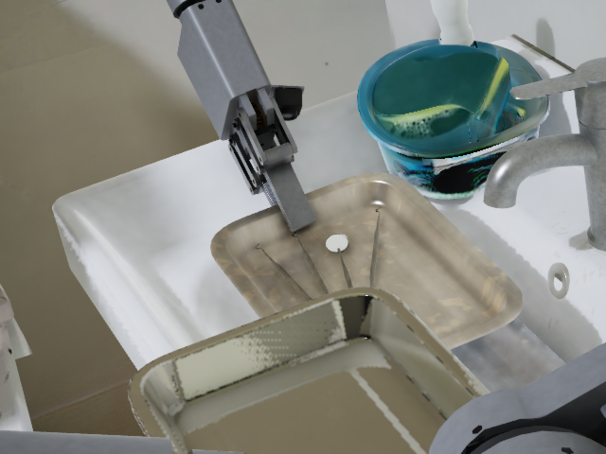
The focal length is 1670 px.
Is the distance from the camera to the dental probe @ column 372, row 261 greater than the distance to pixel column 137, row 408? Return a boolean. true
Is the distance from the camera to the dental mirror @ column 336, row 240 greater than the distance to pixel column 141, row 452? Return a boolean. true
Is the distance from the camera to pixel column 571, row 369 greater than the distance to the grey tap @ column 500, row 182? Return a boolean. false
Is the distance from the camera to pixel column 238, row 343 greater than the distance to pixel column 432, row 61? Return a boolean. false
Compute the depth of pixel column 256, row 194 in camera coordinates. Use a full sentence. From the lens, pixel column 256, row 194 is about 5.1 ft away.
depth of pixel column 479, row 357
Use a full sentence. Pixel column 479, row 357 lies at roughly 4.6 ft from the camera.
